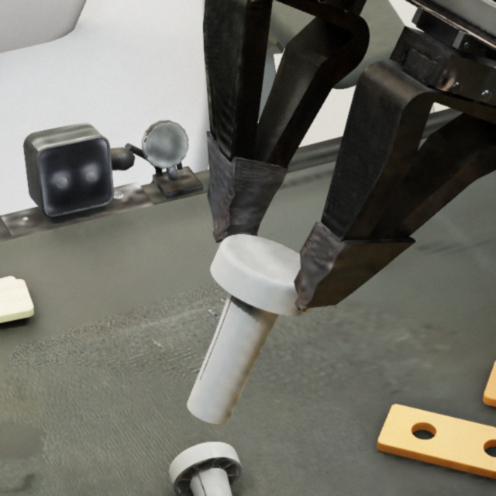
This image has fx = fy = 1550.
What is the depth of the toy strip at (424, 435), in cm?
74.5
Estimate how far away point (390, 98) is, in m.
0.398
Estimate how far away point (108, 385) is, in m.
0.785
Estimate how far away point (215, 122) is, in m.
0.462
